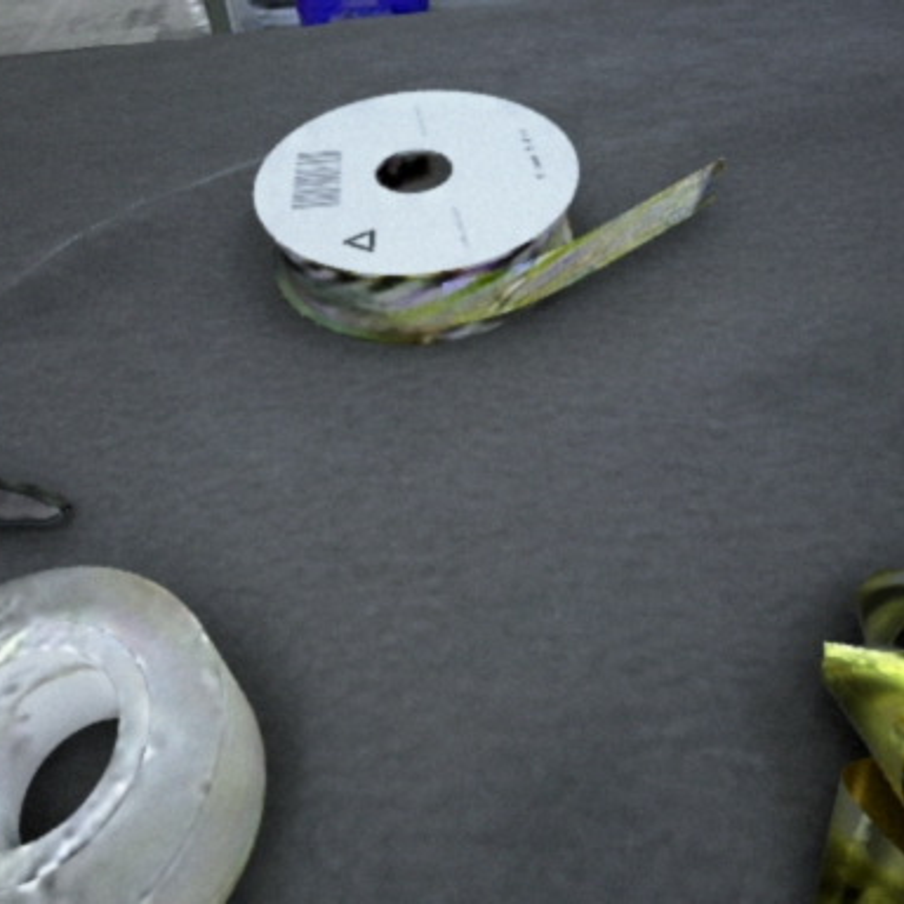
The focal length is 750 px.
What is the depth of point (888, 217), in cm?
19.2
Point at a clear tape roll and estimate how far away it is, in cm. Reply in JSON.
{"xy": [170, 789], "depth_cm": 9.4}
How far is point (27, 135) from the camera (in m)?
0.27
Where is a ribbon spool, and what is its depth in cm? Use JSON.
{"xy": [344, 198], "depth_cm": 18.5}
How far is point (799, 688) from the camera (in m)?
0.12
